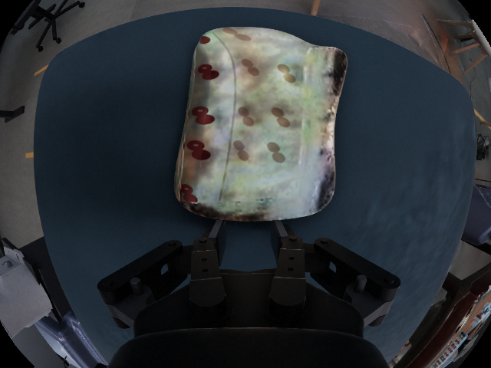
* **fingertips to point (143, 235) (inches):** 4
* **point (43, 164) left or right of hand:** left
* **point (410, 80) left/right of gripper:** right
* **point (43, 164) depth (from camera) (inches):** 6
